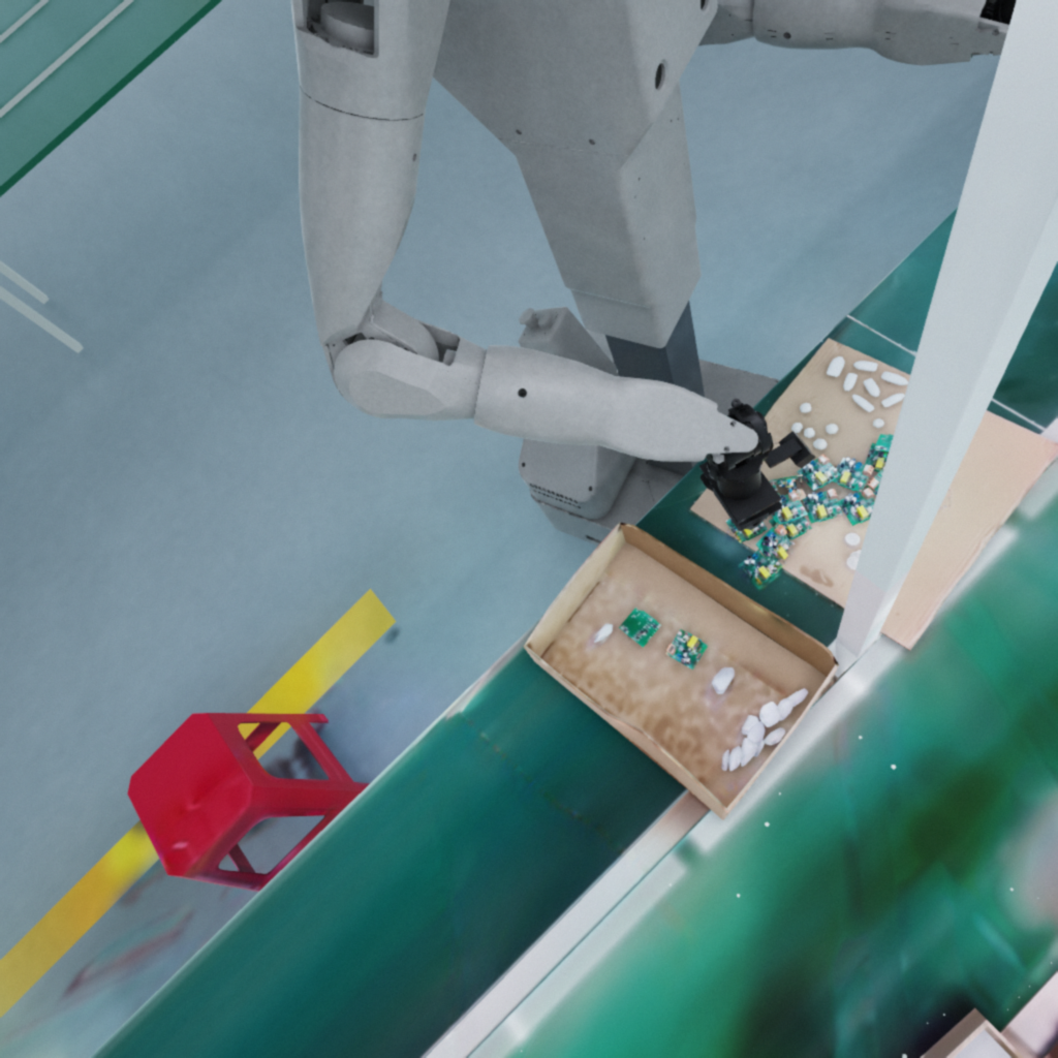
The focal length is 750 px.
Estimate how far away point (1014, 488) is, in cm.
107.3
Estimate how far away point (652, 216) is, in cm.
104.6
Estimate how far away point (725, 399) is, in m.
1.815
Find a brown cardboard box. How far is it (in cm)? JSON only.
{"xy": [625, 567], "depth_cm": 120.3}
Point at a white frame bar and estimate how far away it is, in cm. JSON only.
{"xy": [997, 283], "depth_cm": 35.6}
